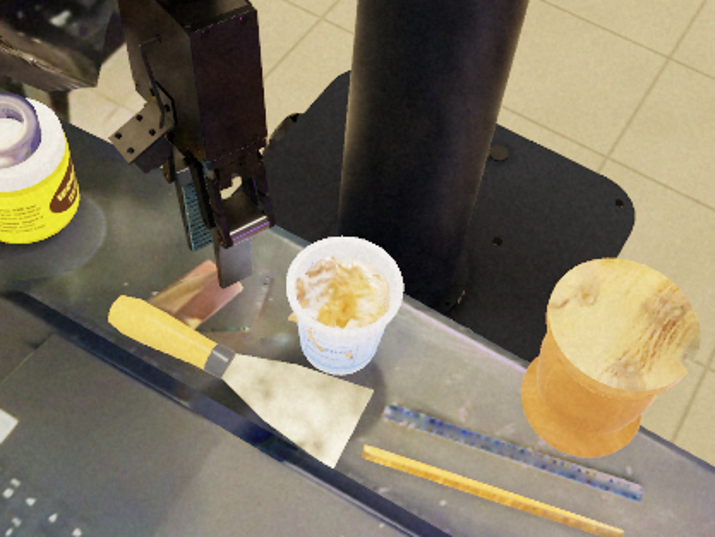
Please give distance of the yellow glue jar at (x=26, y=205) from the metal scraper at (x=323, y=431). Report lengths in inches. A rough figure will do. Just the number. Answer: 10
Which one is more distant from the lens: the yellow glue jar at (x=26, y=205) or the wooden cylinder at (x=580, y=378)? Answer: yellow glue jar
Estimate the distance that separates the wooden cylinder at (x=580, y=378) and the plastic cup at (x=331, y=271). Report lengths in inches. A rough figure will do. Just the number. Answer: 7
